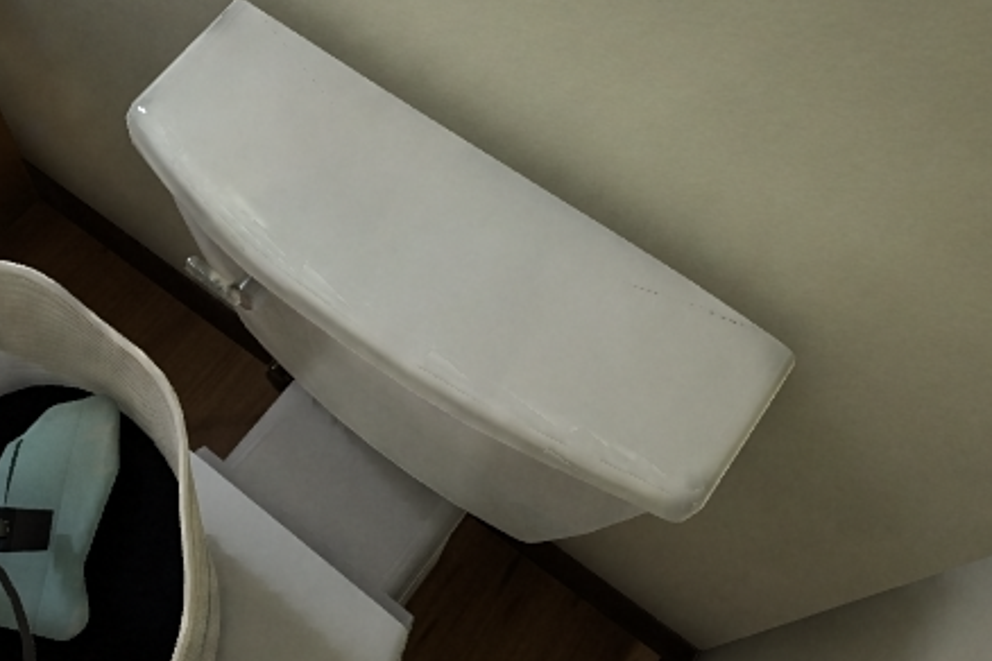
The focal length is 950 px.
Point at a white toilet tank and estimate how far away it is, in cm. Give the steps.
Pixel: (388, 270)
Edge pixels: (152, 84), (738, 453)
Size in pixels = sqrt((738 - 152)**2 + (453 - 84)**2) = 693 px
True size ~ 47.7 cm
Distance from the camera = focal length * true size / size in pixels = 950 * 47.7 / 693 = 65.4 cm
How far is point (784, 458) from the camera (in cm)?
76.5
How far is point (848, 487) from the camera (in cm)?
74.0
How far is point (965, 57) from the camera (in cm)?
43.0
